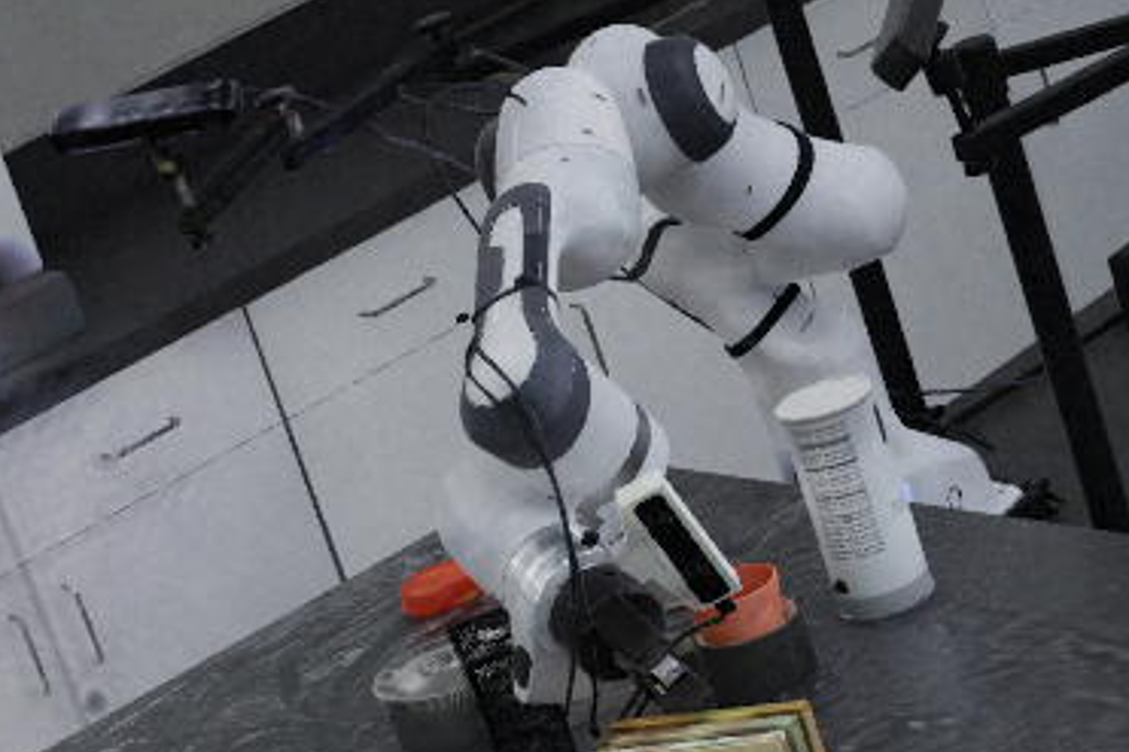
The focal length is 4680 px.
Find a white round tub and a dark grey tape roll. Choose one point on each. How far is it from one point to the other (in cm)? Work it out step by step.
White round tub: at (871, 552), depth ≈ 364.6 cm
Dark grey tape roll: at (783, 671), depth ≈ 359.6 cm
Offset across the image ≈ 12.0 cm
Depth offset = 364.6 − 359.6 = 5.0 cm
Total distance = √(offset across the image² + depth offset²) = √(12.0² + 5.0²) = 13.0 cm
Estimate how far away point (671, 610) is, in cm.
383.5
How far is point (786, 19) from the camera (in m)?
4.482
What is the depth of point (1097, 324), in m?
4.738
